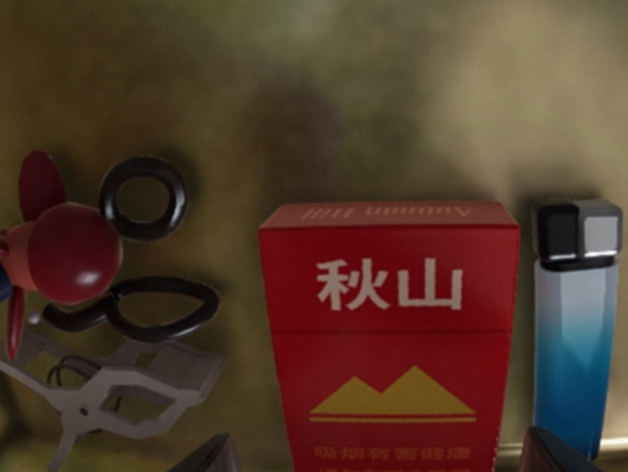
Q: Given the grey plastic clip at (169, 370) and point (406, 349), return the one closer to the camera.
(A) point (406, 349) (B) the grey plastic clip at (169, 370)
A: A
Q: Given point (122, 467) and point (446, 328), return the one closer to the camera.
(A) point (446, 328) (B) point (122, 467)
A: A
Q: How far away from the viewer does point (95, 41) sit?
(A) 4.8 inches (B) 0.7 inches (C) 1.3 inches (D) 2.5 inches
A: A
